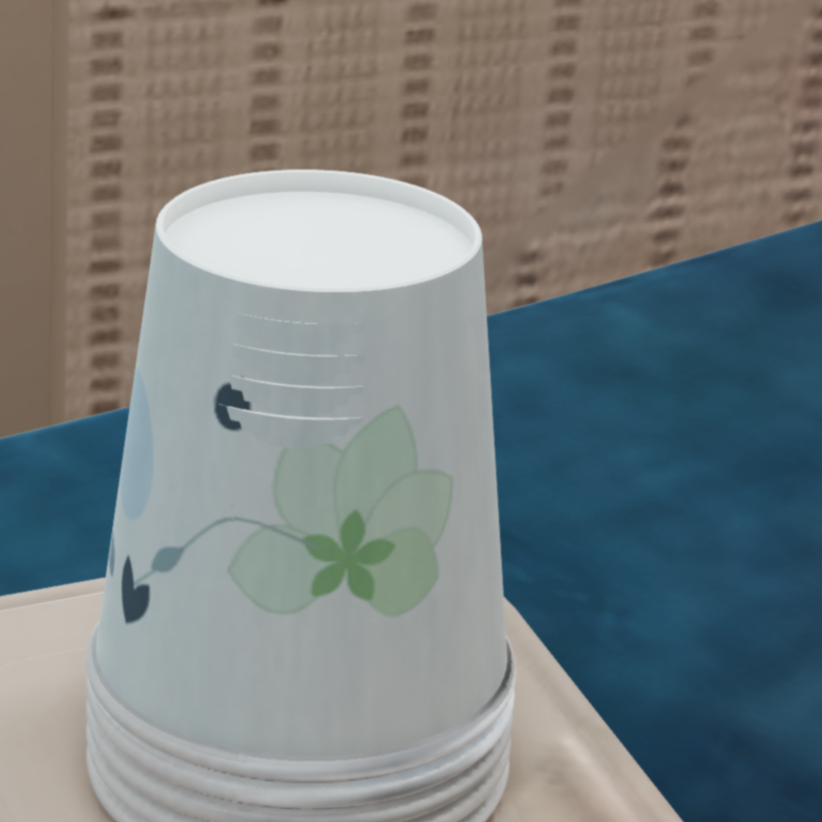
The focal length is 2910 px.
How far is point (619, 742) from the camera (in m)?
0.51
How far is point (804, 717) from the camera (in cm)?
60.5
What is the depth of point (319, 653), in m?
0.45
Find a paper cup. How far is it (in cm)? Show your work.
Location: (372, 639)
Opposite edges: (282, 780), (380, 177)
Size in pixels = √((380 − 282)² + (780 − 177)²) = 611 px
True size ≈ 9.9 cm
Distance = focal length × true size ÷ size in pixels = 2910 × 9.9 ÷ 611 = 47.2 cm
